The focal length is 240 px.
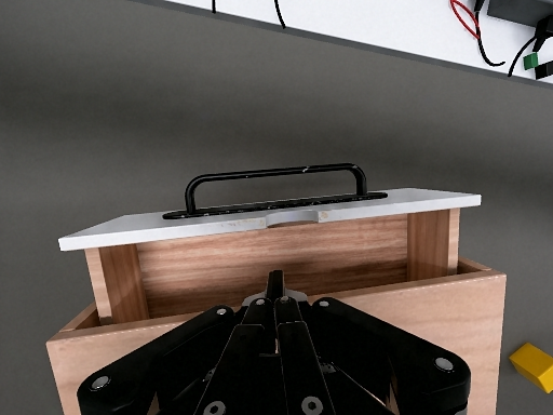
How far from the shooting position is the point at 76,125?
319mm

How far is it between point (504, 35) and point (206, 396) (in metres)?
0.605

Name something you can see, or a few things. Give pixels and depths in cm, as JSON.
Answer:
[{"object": "yellow block", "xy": [538, 372], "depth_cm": 43.2}]

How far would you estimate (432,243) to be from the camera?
0.236m

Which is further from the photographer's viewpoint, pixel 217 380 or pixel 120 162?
pixel 120 162

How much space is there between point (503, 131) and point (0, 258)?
31.74 inches

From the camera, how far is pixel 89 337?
0.157 metres

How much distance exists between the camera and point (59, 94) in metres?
0.311

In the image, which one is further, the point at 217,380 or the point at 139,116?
the point at 139,116

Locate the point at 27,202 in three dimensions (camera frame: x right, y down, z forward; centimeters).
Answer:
(-34.4, -0.7, 32.5)

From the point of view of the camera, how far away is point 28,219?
32.9 centimetres

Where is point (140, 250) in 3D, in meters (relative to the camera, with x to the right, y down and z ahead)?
(-0.137, 0.043, 0.237)

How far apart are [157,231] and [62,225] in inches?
10.95

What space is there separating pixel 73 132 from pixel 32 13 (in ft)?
0.480

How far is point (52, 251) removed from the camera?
339 mm

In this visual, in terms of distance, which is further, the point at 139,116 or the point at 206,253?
the point at 139,116

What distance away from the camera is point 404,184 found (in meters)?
0.393

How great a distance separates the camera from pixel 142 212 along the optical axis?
34.6 cm
